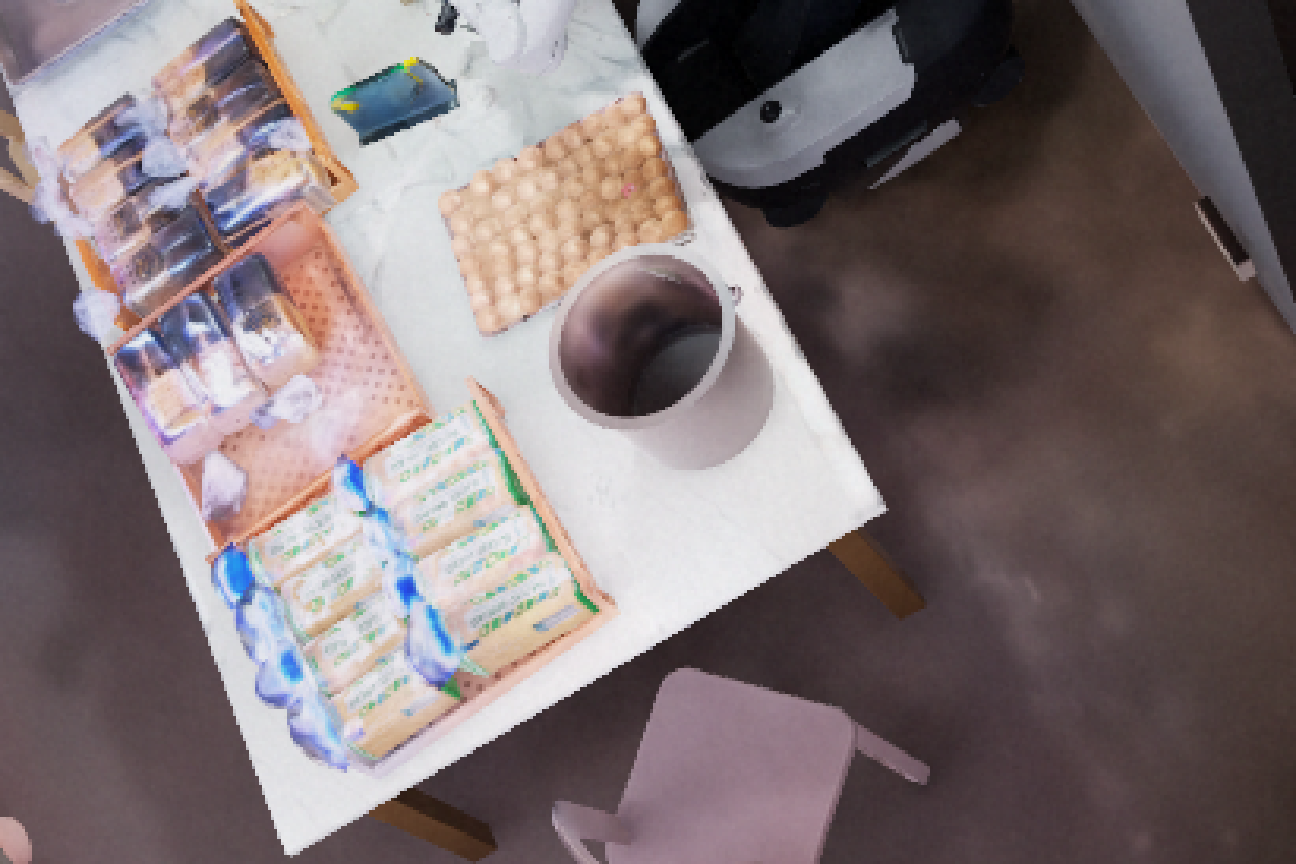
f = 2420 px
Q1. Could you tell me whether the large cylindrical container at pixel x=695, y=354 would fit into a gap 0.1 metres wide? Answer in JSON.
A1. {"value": false}

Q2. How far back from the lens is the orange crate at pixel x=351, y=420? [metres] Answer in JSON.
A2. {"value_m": 4.50}

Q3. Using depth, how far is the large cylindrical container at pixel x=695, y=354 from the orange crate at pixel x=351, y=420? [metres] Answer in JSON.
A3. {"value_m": 0.68}

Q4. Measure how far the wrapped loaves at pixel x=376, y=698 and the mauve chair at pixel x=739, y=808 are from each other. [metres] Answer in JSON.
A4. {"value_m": 0.66}

